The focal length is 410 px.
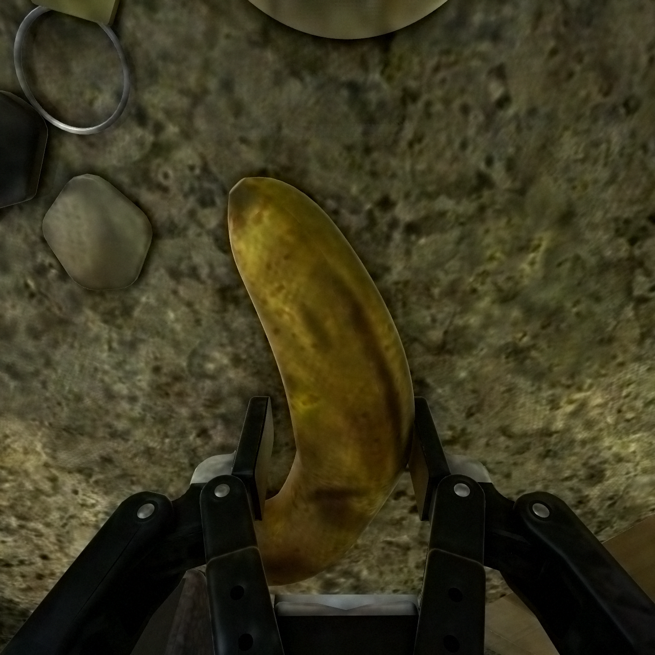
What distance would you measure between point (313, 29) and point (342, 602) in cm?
13.1

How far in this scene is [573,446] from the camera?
17.0 cm

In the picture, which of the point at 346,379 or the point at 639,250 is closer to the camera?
the point at 346,379

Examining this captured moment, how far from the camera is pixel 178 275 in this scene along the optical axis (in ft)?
0.442

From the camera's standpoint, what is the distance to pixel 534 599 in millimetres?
106

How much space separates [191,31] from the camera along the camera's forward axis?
105 millimetres

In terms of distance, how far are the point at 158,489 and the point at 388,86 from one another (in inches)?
7.01

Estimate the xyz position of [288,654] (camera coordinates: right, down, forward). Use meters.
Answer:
(-0.007, 0.063, 0.078)

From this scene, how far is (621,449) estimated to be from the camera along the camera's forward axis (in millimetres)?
171

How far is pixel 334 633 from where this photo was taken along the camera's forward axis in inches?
3.20

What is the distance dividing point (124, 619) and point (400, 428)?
0.088 m

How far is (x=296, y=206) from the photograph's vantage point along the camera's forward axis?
106mm

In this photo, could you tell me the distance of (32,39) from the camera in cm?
10.6

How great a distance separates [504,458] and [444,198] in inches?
4.48

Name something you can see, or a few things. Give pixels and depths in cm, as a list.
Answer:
- banana (345,456): 12.3 cm

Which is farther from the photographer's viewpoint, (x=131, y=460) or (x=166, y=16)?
(x=131, y=460)

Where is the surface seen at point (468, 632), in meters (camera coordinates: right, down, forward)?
(0.026, 0.057, 0.076)
